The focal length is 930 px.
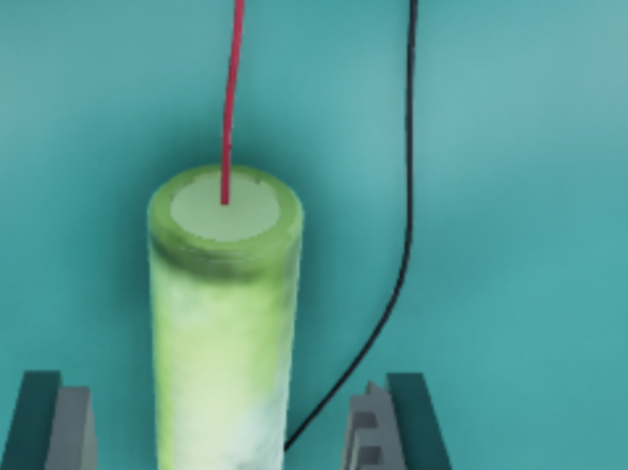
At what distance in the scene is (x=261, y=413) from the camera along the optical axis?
0.095m

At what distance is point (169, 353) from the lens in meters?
0.090

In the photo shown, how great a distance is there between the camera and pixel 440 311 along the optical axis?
0.349 ft

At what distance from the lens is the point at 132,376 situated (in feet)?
0.358

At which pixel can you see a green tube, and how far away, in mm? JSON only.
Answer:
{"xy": [208, 326], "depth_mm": 85}

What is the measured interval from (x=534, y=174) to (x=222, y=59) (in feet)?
0.111

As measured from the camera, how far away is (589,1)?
0.275ft

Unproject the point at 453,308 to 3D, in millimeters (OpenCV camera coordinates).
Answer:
(15, 8, 106)

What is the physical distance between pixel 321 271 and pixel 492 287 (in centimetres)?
1.9

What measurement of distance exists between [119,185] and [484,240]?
0.127 feet

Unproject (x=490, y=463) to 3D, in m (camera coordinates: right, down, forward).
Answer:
(0.022, 0.029, 0.125)

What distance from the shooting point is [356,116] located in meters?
0.089

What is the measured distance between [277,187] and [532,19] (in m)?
0.027

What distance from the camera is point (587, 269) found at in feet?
0.342

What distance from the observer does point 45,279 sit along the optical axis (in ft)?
0.323
